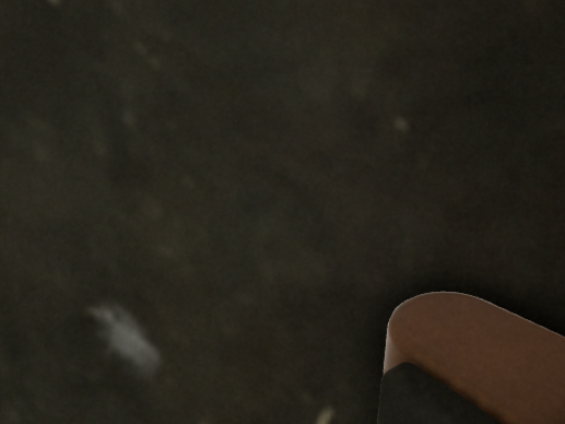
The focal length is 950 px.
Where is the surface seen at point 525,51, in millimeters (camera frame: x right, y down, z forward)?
(29, -19, 113)

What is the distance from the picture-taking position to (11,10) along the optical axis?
0.409 ft

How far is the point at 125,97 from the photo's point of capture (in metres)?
0.126

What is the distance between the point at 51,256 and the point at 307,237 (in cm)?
3.8

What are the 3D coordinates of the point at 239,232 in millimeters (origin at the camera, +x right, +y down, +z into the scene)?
(-6, 3, 129)

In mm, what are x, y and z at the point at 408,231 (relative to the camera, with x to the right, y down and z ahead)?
(16, 2, 124)

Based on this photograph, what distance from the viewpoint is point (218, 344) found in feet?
0.448

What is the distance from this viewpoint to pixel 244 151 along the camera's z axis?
0.410ft

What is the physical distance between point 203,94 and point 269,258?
0.024 meters

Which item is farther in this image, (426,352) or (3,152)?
(3,152)

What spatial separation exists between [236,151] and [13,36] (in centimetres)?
3.4

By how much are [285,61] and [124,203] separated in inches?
1.22

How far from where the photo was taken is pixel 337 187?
0.407 ft

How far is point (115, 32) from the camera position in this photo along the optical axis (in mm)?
123

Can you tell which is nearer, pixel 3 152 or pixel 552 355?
pixel 552 355

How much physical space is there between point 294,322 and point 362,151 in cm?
2.7

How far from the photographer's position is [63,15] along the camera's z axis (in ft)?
0.405

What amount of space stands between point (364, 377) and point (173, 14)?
56 mm

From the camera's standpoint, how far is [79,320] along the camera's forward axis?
0.460 feet

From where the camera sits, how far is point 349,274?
0.128 metres
